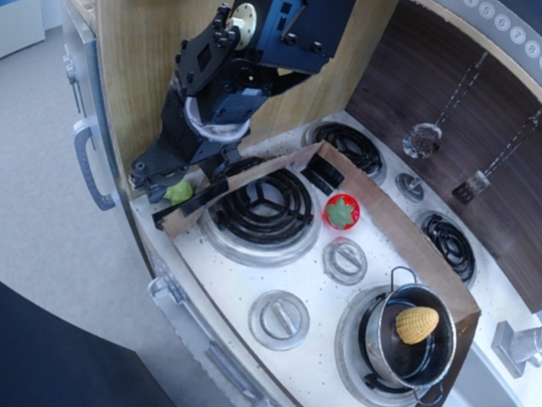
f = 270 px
From the camera's viewpoint, is pixel (151, 289) closer in than the appliance door at (98, 124)? True or false?

false

what is distance of the silver skimmer at (434, 149) to the camera

about 30.2 cm

Which sits further from the lens, the yellow corn at (410, 326) or pixel (508, 233)?

pixel (508, 233)

Which is the far one, pixel (395, 277) or the metal pot at (380, 342)?

pixel (395, 277)

